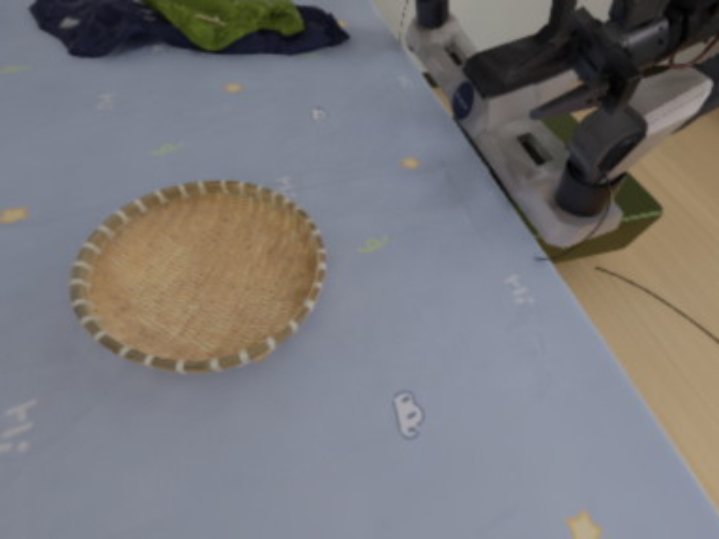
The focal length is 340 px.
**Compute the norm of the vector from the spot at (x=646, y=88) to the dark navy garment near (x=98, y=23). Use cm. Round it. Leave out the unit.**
105

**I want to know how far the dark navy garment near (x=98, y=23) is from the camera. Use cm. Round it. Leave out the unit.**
79

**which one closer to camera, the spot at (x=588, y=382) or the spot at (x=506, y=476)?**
spot at (x=506, y=476)

